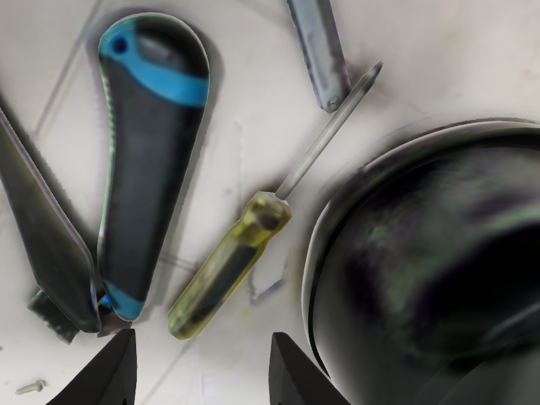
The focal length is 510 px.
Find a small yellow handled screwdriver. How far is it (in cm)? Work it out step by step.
Location: (182, 315)
Edges: (174, 337), (381, 61)
Apparent size = √((381 − 174)² + (337 − 61)²) = 345 px
True size ≈ 15.7 cm
Depth = focal length × true size ÷ apparent size = 510 × 15.7 ÷ 345 = 23.2 cm
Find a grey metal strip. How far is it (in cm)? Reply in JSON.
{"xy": [313, 41], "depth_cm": 20.3}
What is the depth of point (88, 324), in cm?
24.2
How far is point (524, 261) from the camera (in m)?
0.17
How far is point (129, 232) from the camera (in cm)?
22.1
